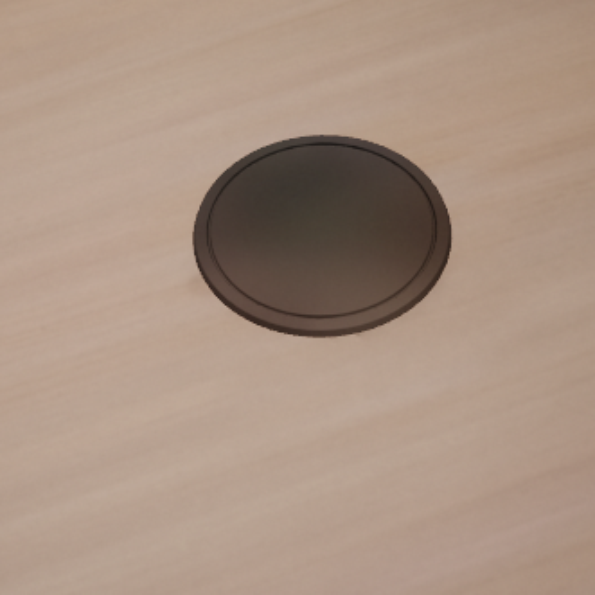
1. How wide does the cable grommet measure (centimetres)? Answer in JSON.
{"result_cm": 4.9}
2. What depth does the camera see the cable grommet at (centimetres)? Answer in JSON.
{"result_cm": 23.6}
